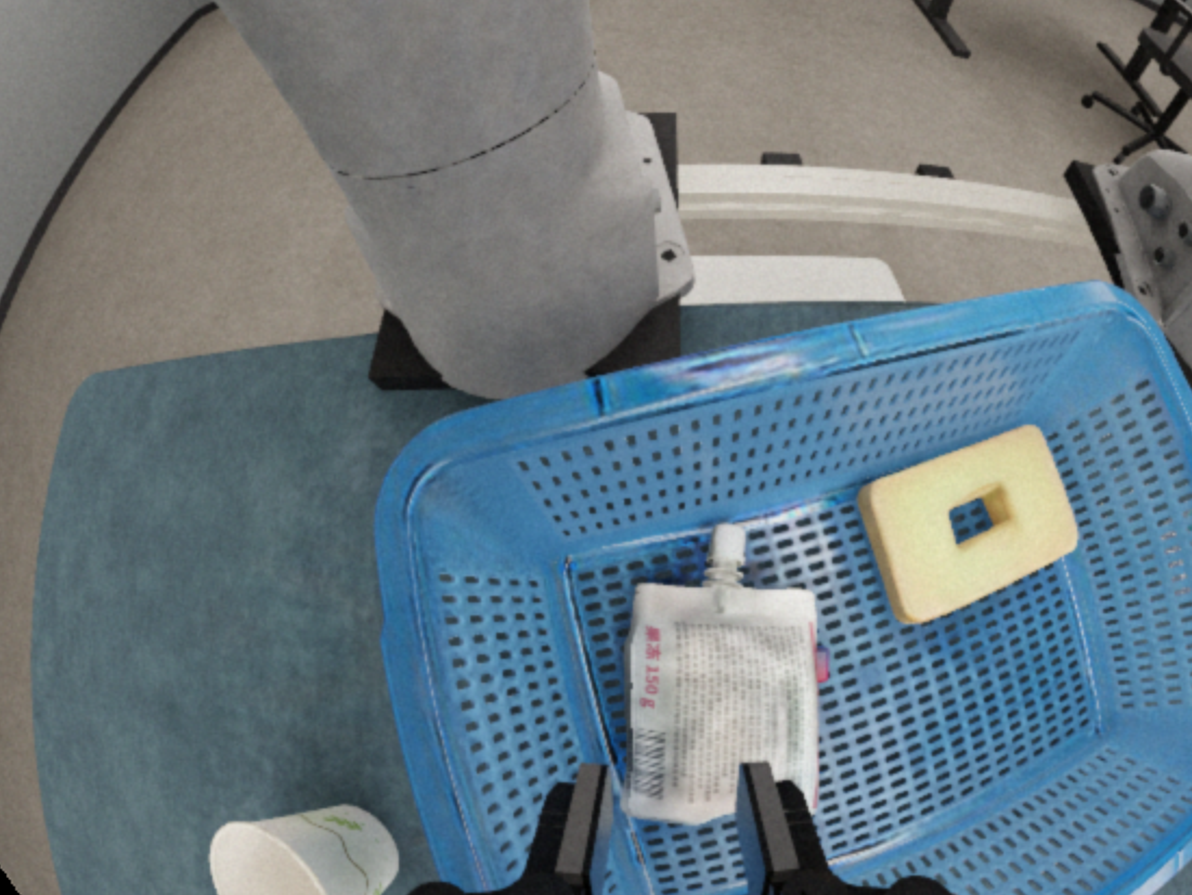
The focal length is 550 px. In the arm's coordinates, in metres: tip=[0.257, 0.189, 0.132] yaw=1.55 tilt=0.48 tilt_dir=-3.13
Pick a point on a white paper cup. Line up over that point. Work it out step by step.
White paper cup: at (274, 889)
Spot straight below the gripper: (674, 731)
Error right in the image: about -0.190 m
Error up in the image: about -0.109 m
Image right, in the arm's axes = (cos(yaw), sin(yaw)) = (cos(1.55), sin(1.55)) = (0.021, 1.000)
Image up, in the arm's axes = (-sin(yaw), cos(yaw)) = (-1.000, 0.021)
Move = error right * image right + error up * image up = -0.190 * (0.021, 1.000) + (-0.109) * (-1.000, 0.021) = (0.105, -0.192) m
New position = tip + move = (0.257, 0.189) + (0.105, -0.192) = (0.362, -0.003) m
Distance to move = sqrt(0.105^2 + (-0.192)^2) = 0.219 m
Lined up before the move (within 0.02 m)? 0.219 >= 0.02, so no
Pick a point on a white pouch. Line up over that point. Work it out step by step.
White pouch: at (698, 692)
Spot straight below the gripper: (674, 731)
Error right in the image: about 0.010 m
Error up in the image: about 0.016 m
Image right, in the arm's axes = (cos(yaw), sin(yaw)) = (cos(1.55), sin(1.55)) = (0.021, 1.000)
Image up, in the arm's axes = (-sin(yaw), cos(yaw)) = (-1.000, 0.021)
Move = error right * image right + error up * image up = 0.010 * (0.021, 1.000) + 0.016 * (-1.000, 0.021) = (-0.016, 0.010) m
New position = tip + move = (0.257, 0.189) + (-0.016, 0.010) = (0.241, 0.199) m
Distance to move = sqrt((-0.016)^2 + 0.010^2) = 0.019 m
Lined up before the move (within 0.02 m)? 0.019 < 0.02, so yes
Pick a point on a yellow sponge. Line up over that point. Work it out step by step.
Yellow sponge: at (900, 525)
Spot straight below the gripper: (674, 731)
Error right in the image: about 0.102 m
Error up in the image: about 0.084 m
Image right, in the arm's axes = (cos(yaw), sin(yaw)) = (cos(1.55), sin(1.55)) = (0.021, 1.000)
Image up, in the arm's axes = (-sin(yaw), cos(yaw)) = (-1.000, 0.021)
Move = error right * image right + error up * image up = 0.102 * (0.021, 1.000) + 0.084 * (-1.000, 0.021) = (-0.082, 0.104) m
New position = tip + move = (0.257, 0.189) + (-0.082, 0.104) = (0.175, 0.293) m
Distance to move = sqrt((-0.082)^2 + 0.104^2) = 0.132 m
Lined up before the move (within 0.02 m)? 0.132 >= 0.02, so no
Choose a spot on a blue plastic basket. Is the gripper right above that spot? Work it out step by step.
Blue plastic basket: at (454, 508)
Spot straight below the gripper: (674, 731)
Error right in the image: about -0.076 m
Error up in the image: about 0.082 m
Image right, in the arm's axes = (cos(yaw), sin(yaw)) = (cos(1.55), sin(1.55)) = (0.021, 1.000)
Image up, in the arm's axes = (-sin(yaw), cos(yaw)) = (-1.000, 0.021)
Move = error right * image right + error up * image up = -0.076 * (0.021, 1.000) + 0.082 * (-1.000, 0.021) = (-0.084, -0.074) m
New position = tip + move = (0.257, 0.189) + (-0.084, -0.074) = (0.173, 0.115) m
Distance to move = sqrt((-0.084)^2 + (-0.074)^2) = 0.112 m
Lined up (within 0.02 m)? 0.112 >= 0.02, so no
